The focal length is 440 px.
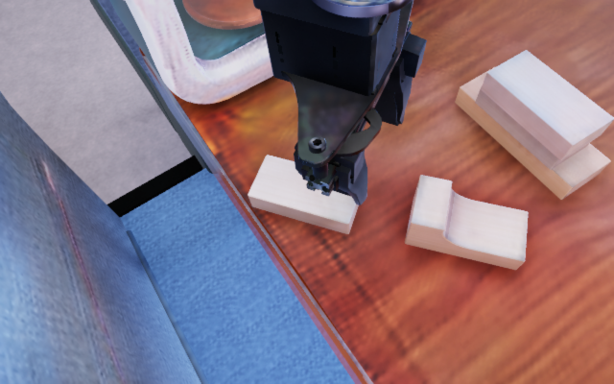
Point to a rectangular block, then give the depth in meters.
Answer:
[520,96], 0.234 meters

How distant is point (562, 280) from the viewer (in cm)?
22.9

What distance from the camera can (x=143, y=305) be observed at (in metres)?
0.443

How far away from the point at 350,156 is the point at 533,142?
133 mm

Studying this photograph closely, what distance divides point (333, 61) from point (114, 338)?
29.7 centimetres

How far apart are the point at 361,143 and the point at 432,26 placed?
0.203 meters

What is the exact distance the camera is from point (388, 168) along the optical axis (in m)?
0.270

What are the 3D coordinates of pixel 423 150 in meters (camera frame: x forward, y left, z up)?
(0.275, -0.073, 0.026)

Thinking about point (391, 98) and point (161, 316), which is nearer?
point (391, 98)

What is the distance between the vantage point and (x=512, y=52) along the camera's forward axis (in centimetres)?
30.9

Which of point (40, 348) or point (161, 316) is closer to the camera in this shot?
point (40, 348)

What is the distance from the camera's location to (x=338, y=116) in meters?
0.167

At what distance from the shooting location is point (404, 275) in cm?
23.7

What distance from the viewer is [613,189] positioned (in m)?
0.252

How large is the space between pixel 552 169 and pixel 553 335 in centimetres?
9.0

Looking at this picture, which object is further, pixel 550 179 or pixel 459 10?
pixel 459 10

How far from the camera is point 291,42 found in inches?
6.49

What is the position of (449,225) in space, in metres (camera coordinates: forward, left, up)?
(0.229, -0.075, -0.017)
